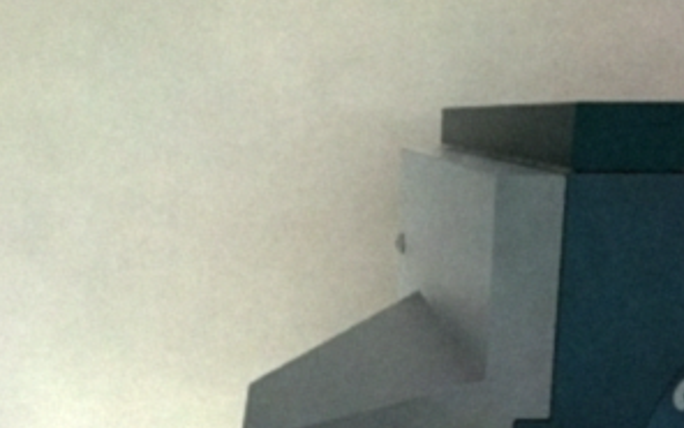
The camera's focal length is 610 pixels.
Quick one: depth of point x=511, y=362? (in cm) No need to be exact. Format: JSON
Answer:
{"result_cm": 9}
Distance, point x=197, y=91 to point x=384, y=183? (in cm) No need to be exact. Format: JSON
Answer:
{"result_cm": 9}
depth from camera for point x=86, y=412
(in cm) No need to be exact. Format: JSON
Answer:
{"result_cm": 29}
If you measured straight from point x=500, y=86 to point x=322, y=299 with a ruler, what would you get? (in cm) No need to be exact. Format: JSON
Answer:
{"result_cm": 11}
What's the as-the-crow-flies distance from point x=86, y=412 to point x=507, y=82? (in cm) No need to be exact. Format: JSON
Answer:
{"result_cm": 25}
Estimate depth: point x=500, y=86. (in cm) No need to be exact. Format: JSON
Answer:
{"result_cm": 23}
Camera-to-point x=384, y=183 range? (in cm) No need to be exact. Format: JSON
Answer:
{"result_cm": 25}
the depth at point x=197, y=91? (in cm) No need to be exact. Format: JSON
Answer:
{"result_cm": 25}
